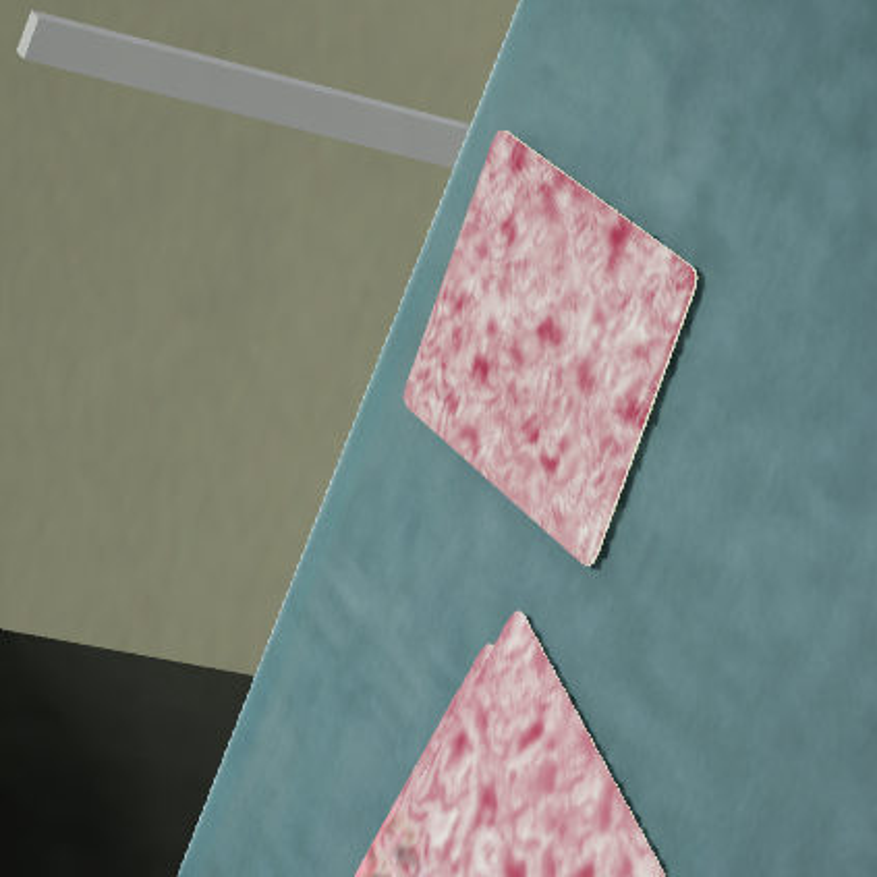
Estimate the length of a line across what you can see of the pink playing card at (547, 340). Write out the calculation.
True span ~ 5.6 cm
Endpoints: (495, 484), (599, 199)
Span in pixels = sqrt((599 - 495)**2 + (484 - 199)**2) = 303 px
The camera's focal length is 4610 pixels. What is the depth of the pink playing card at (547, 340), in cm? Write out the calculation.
Depth = focal length * true span / span in pixels = 4610 * 5.6 / 303 = 85.2 cm
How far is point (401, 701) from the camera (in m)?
0.860
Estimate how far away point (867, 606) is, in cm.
73.6
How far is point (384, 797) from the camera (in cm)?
85.8
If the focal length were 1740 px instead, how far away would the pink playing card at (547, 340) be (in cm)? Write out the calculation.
Depth = focal length * true span / span in pixels = 1740 * 5.6 / 303 = 32.2 cm
